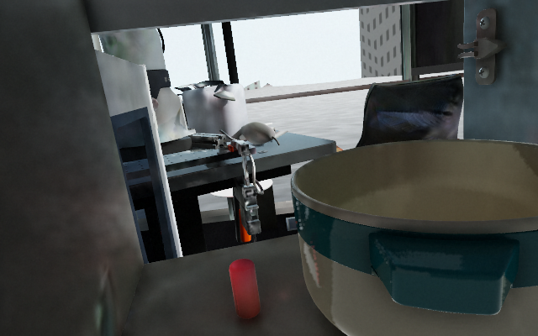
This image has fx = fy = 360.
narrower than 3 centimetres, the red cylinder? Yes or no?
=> yes
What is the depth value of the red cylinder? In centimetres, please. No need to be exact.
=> 16
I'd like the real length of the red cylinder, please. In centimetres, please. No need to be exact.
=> 3
